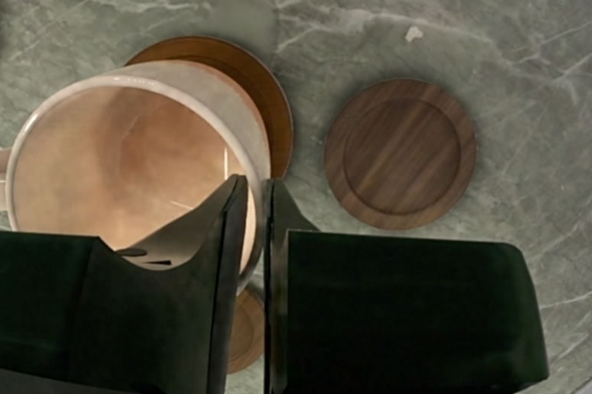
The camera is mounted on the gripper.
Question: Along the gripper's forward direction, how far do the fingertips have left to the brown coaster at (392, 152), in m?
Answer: Estimated 0.073 metres.

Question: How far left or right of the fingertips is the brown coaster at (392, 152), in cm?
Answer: I'd say 6.7 centimetres right.

